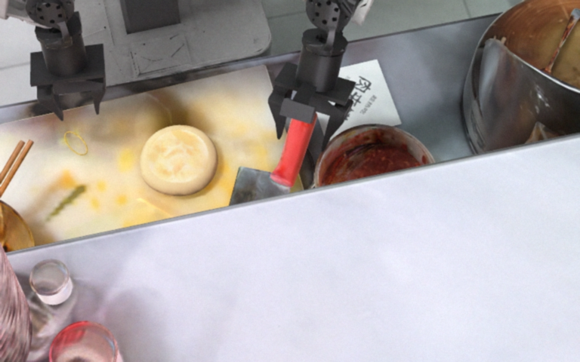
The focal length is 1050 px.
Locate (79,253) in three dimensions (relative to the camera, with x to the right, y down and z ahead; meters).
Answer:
(-0.232, 0.080, 1.155)

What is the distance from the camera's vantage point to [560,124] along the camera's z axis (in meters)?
1.346

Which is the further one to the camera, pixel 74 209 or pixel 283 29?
pixel 283 29

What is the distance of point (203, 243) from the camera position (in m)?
1.163

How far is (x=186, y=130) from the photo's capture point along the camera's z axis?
1557mm

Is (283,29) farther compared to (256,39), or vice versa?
(283,29)

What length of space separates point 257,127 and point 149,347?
553 millimetres

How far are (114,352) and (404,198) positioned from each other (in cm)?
37.4

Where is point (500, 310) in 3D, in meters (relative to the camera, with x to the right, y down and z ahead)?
(0.228, 0.140, 1.134)

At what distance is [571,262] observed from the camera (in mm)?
1161

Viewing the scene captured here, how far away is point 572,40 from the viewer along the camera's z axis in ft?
5.227

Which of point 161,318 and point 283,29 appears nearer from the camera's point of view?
point 161,318

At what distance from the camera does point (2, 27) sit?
2612 mm

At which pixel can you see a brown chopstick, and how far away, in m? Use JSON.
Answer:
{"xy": [1, 176], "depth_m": 1.452}

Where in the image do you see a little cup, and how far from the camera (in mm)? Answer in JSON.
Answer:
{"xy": [54, 283], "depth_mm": 1102}

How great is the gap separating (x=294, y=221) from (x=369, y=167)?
0.381 m

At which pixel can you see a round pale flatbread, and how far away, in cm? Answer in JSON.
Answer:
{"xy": [193, 167], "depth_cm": 153.0}

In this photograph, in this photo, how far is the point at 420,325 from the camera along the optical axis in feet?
3.689

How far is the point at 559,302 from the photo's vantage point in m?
1.140

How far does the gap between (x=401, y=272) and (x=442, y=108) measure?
0.535 metres
